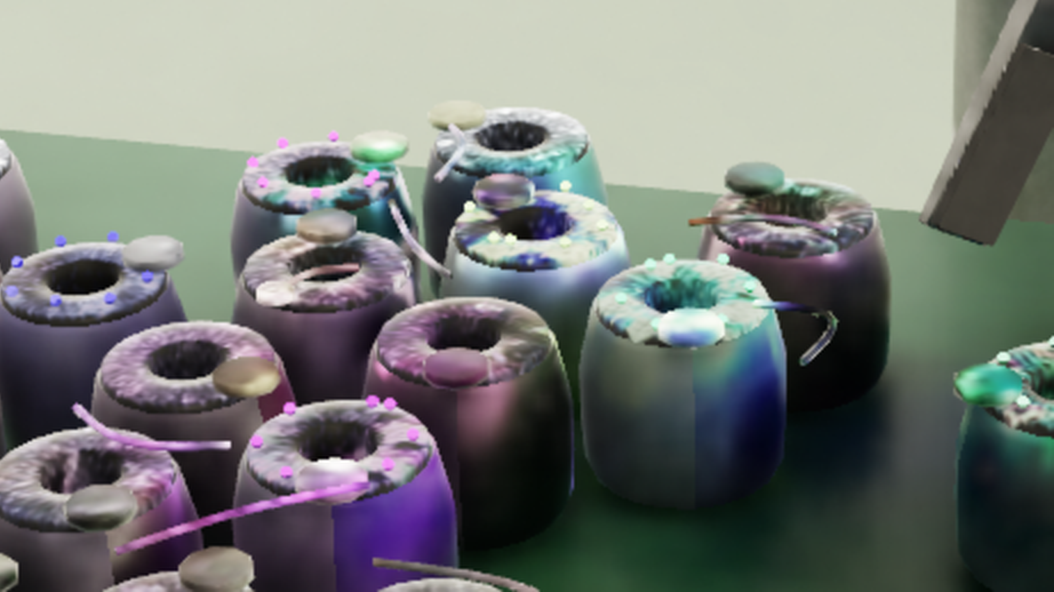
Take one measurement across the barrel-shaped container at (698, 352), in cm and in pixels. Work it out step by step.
True span: about 6.4 cm
Endpoints: (639, 502), (733, 267)
Span in the image = sqrt((733 - 639)^2 + (502 - 267)^2) = 253 px
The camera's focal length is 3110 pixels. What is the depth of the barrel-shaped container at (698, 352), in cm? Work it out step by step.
Depth = focal length * true span / span in the image = 3110 * 6.4 / 253 = 78.7 cm
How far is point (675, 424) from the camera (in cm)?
75.6
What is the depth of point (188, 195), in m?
0.948
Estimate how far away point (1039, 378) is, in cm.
72.8
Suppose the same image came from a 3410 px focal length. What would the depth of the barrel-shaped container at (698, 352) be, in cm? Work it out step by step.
Depth = focal length * true span / span in the image = 3410 * 6.4 / 253 = 86.3 cm
